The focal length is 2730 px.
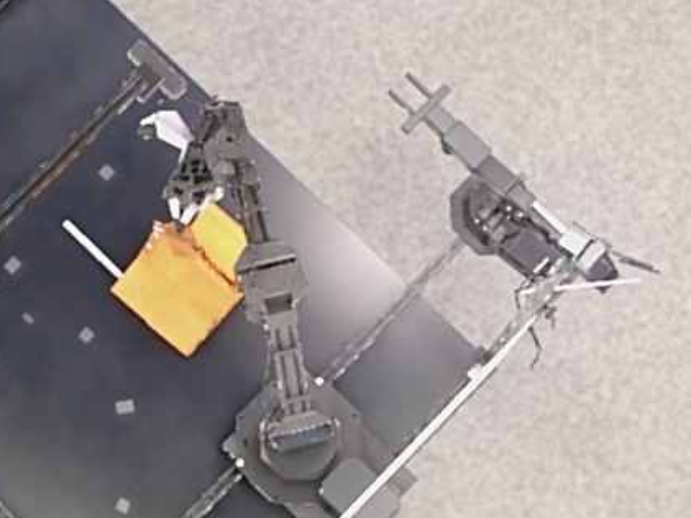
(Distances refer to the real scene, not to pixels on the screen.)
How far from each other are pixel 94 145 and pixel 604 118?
4.076ft

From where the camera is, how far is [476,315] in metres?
5.31

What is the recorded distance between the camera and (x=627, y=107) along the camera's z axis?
5393 mm

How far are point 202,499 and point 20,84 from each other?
76.3 centimetres

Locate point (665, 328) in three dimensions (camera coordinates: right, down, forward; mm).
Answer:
(625, 136, 5326)

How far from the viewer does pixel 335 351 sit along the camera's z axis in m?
4.54

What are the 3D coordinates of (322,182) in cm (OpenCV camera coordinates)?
(-4.5, -14.9, 533.9)

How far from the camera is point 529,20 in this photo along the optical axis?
5412mm

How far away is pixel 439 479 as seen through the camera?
17.249 ft

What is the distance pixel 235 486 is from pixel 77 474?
10.18 inches

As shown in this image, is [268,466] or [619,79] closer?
[268,466]

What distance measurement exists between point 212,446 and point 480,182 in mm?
626

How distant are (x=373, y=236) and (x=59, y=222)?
94.2cm

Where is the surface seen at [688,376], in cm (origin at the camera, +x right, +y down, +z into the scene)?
(66.8, 22.9, 531.3)

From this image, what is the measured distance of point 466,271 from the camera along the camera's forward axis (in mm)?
5325

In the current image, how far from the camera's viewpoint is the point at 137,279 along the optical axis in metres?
4.51

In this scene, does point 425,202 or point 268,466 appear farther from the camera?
point 425,202

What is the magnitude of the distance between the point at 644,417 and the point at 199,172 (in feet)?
4.46

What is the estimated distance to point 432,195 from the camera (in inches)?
210.46

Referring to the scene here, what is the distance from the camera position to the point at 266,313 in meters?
4.11
